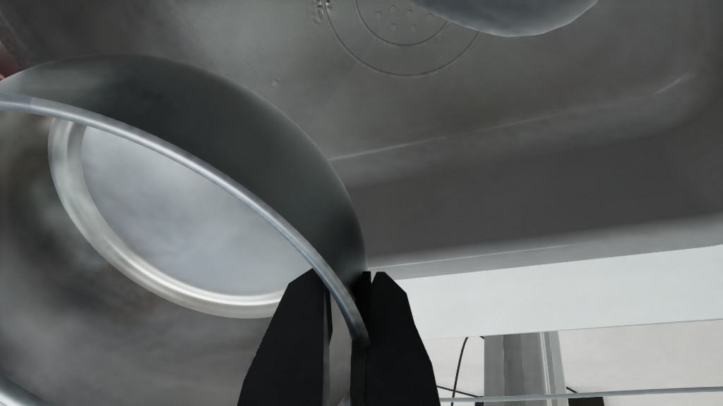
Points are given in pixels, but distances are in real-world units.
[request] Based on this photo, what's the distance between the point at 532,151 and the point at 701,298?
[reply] about 0.082 metres
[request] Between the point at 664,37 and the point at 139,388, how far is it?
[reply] about 0.217 metres
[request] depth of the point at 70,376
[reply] about 0.152 metres
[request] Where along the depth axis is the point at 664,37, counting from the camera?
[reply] about 0.189 metres
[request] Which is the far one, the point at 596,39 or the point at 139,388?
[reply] the point at 596,39
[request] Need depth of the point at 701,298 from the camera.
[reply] about 0.190 metres
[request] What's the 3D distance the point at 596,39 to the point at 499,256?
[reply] about 0.090 metres
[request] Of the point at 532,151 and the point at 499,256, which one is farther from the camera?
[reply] the point at 532,151
